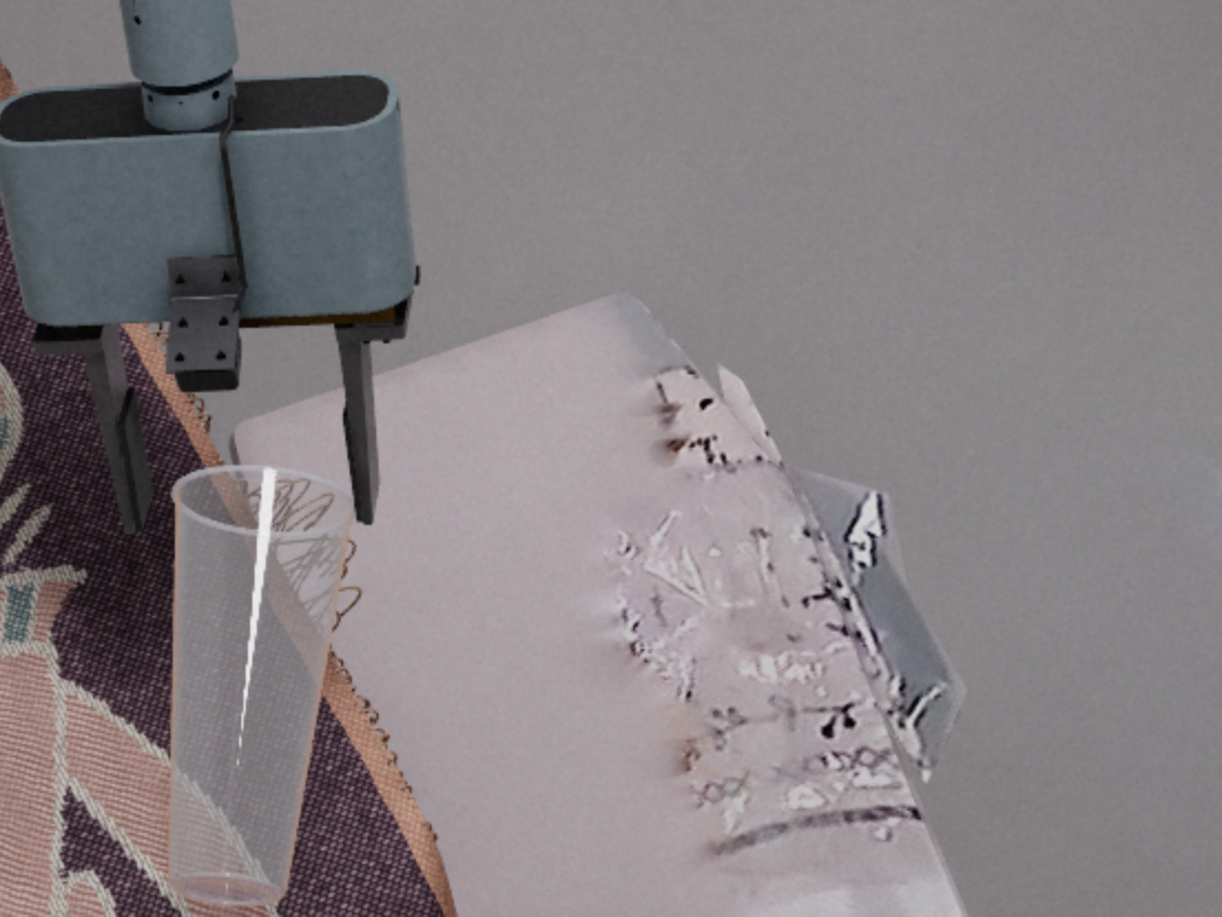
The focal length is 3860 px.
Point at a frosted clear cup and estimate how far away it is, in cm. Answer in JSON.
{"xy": [273, 541], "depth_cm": 161.0}
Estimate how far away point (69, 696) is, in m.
1.661
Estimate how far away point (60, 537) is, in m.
1.702
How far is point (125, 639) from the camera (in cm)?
167.2
